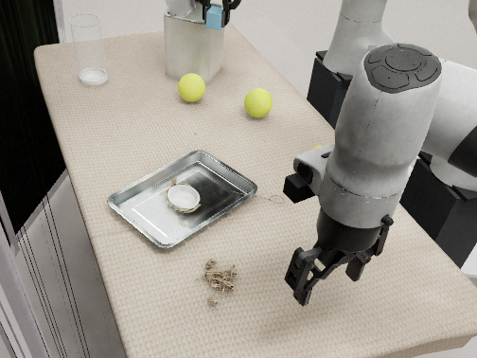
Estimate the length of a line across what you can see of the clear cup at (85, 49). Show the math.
Physical size ~ 7.0 cm
Edges: (74, 52), (103, 47)
Size in the image = sqrt((103 - 74)**2 + (52 - 47)**2) = 29 px
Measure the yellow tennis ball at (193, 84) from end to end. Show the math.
Physical size ~ 6.6 cm
Edges: (181, 97), (201, 77)
Size in the image = sqrt((201 - 181)**2 + (97 - 77)**2) = 28 px
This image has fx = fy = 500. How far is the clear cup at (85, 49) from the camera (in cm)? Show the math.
Distance from the camera = focal length * physical size / size in the image = 500 * 7.0 / 29 = 120.7 cm
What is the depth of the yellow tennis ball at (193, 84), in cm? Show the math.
Distance from the camera = focal length * physical size / size in the image = 500 * 6.6 / 28 = 117.9 cm
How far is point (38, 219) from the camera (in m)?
1.896
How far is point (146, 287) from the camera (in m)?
0.840
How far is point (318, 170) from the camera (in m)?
0.570
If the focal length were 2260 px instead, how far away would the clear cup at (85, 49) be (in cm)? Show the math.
Distance from the camera = focal length * physical size / size in the image = 2260 * 7.0 / 29 = 545.5 cm
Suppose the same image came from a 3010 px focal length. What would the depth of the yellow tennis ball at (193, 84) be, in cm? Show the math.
Distance from the camera = focal length * physical size / size in the image = 3010 * 6.6 / 28 = 709.5 cm
